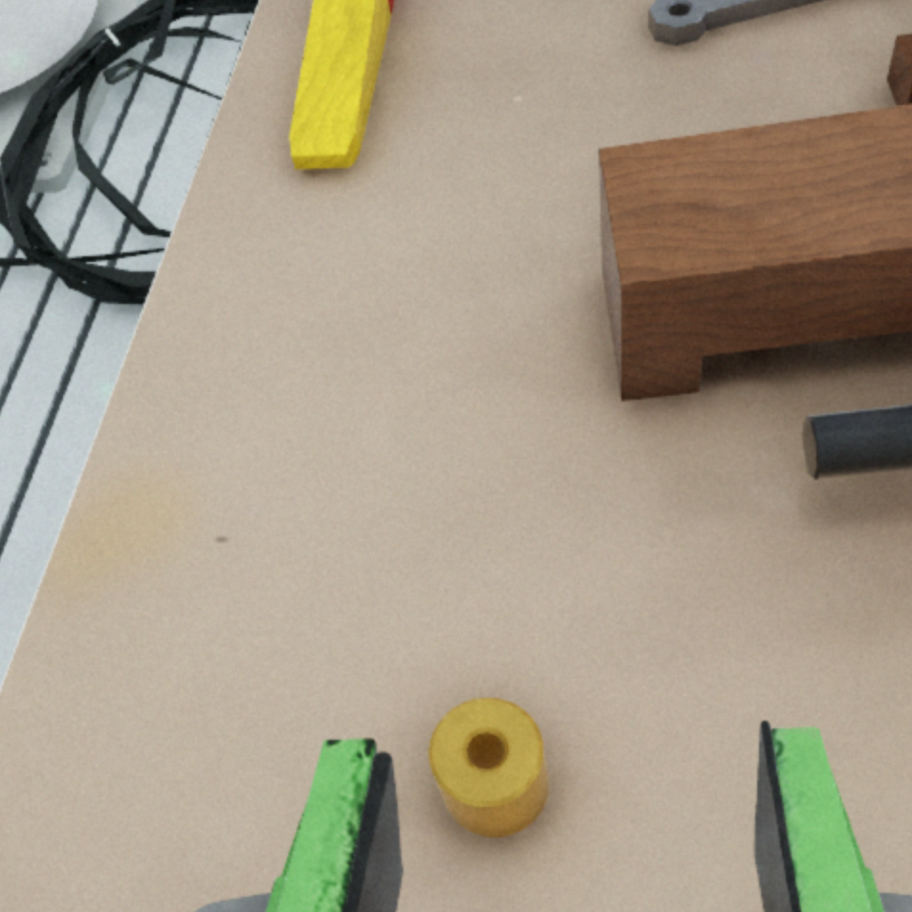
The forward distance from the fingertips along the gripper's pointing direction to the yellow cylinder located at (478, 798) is eight centimetres.
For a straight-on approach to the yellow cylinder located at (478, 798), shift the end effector two centimetres to the left and seven centimetres down.
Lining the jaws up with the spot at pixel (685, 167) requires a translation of three centimetres to the right and five centimetres up.
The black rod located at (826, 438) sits fifteen centimetres from the gripper's fingertips.
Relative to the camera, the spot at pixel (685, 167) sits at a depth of thirty-one centimetres.
